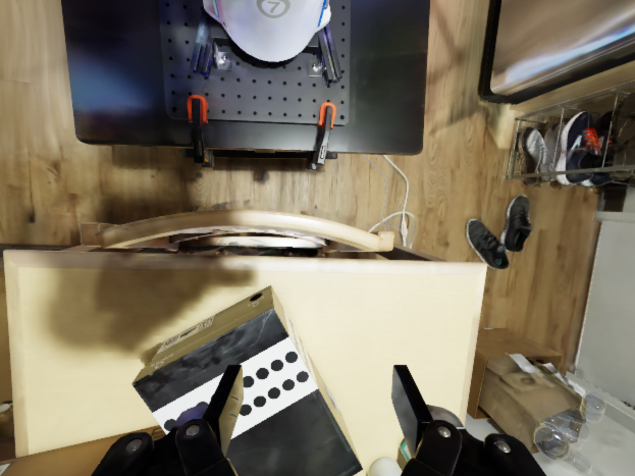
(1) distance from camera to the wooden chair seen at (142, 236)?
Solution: 16.3in from the camera.
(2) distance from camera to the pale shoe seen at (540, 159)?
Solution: 55.3in from the camera.
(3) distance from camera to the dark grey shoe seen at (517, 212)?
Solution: 58.8in from the camera.
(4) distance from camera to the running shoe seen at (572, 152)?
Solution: 48.7in from the camera.
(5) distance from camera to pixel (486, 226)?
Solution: 60.4in from the camera.
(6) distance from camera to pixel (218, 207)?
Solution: 49.7in from the camera.
